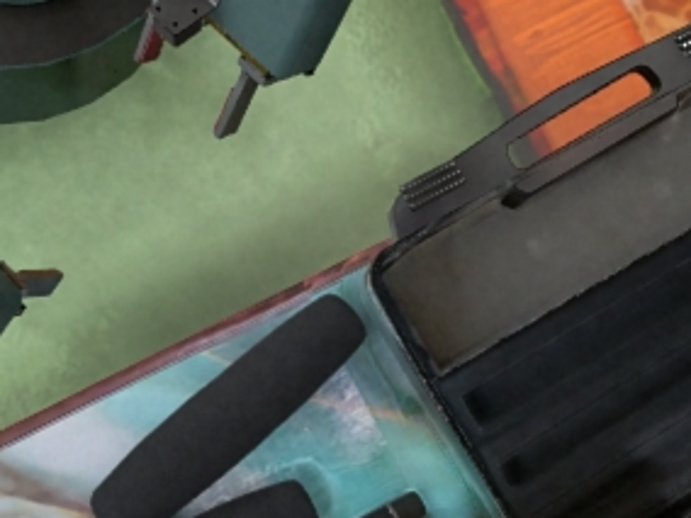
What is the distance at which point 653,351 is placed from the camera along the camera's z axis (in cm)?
107.4

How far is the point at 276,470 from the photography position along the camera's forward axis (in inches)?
41.22

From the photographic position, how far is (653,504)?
105.1 cm

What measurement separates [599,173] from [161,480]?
41.1 cm

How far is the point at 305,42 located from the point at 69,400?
1.043ft

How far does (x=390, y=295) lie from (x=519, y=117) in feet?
0.529

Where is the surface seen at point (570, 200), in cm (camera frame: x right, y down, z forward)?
(16.9, -4.4, 112.3)

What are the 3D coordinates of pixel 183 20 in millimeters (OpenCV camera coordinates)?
(-100, -148, 902)

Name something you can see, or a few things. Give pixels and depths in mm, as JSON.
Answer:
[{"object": "black foam microphone", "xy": [244, 414], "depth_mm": 994}]

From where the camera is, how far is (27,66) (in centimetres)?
160.7

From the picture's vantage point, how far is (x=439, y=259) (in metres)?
1.091

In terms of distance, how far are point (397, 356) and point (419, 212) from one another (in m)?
0.104

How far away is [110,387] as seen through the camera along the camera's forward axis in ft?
3.390

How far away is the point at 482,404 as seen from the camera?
3.452 feet

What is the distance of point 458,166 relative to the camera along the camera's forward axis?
1.069m
